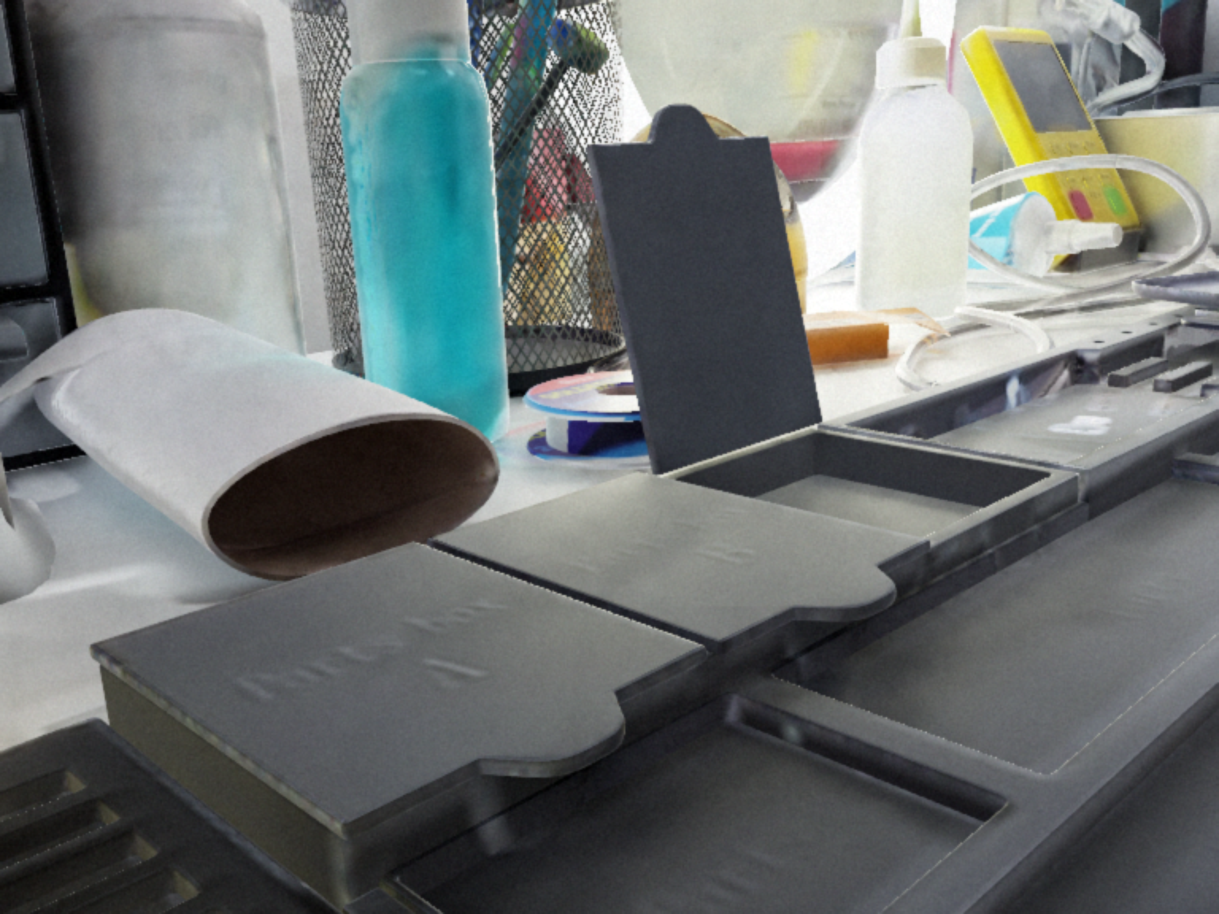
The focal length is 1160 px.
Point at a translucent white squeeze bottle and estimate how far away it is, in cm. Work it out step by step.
Location: (892, 194)
Opposite edges: (857, 200), (969, 203)
Size in the image = sqrt((969 - 857)^2 + (203 - 200)^2) = 112 px
Physical size ≈ 3.5 cm
Depth = focal length * physical size / size in the image = 1160 * 3.5 / 112 = 36.2 cm
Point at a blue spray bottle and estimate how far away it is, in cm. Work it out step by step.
Location: (446, 267)
Opposite edges: (354, 257), (499, 248)
Size in the image = sqrt((499 - 354)^2 + (257 - 248)^2) = 145 px
Physical size ≈ 2.9 cm
Depth = focal length * physical size / size in the image = 1160 * 2.9 / 145 = 23.2 cm
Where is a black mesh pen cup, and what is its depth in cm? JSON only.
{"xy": [526, 351], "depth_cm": 34.2}
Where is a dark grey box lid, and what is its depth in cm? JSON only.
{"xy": [292, 692], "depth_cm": 11.1}
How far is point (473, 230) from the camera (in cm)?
23.0
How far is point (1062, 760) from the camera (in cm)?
11.1
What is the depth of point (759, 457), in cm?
19.6
